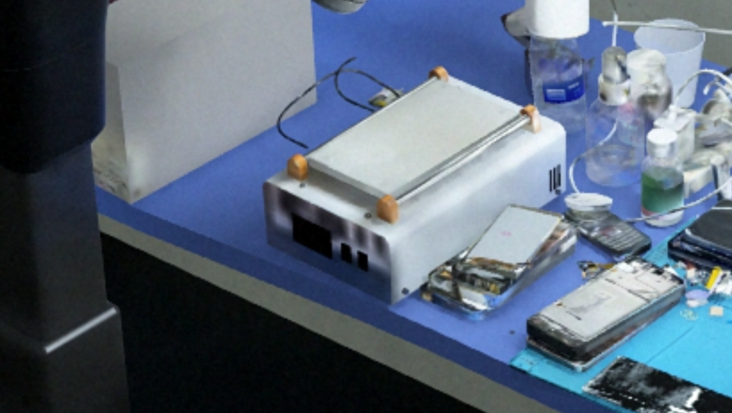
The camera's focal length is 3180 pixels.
The white heated separation platform at [454, 167] from the black phone back panel at [652, 387], distance? No need to be exact.
Answer: 1 foot
Estimate the distance between the camera and the surface at [495, 122].
[a] 11 feet [b] 28 feet [c] 18 feet [d] 7 feet
Answer: [a] 11 feet
Distance of the black phone back panel at [652, 387] from camera < 5 feet?
[a] No [b] Yes
Answer: [a] No
Between the surface at [495, 122] and the surface at [700, 140], how far is it?
[a] 2 feet [b] 1 foot
Answer: [b] 1 foot
Determine whether the clear plastic bottle at [613, 156] is located at a distance greater than 20 feet from the camera.
[a] Yes [b] No
Answer: [b] No
Work out how far the white heated separation platform at [454, 167] is from the camera's viewpoint.
[a] 11 feet [b] 22 feet
Answer: [a] 11 feet
Give me the direct distance from the clear plastic bottle at [613, 156] to the surface at [9, 133].
[a] 1 foot [b] 2 feet
Answer: [b] 2 feet
Please tell me the depth of the surface at [711, 245] as seen from the camera.
[a] 20 feet [b] 11 feet
Answer: [b] 11 feet
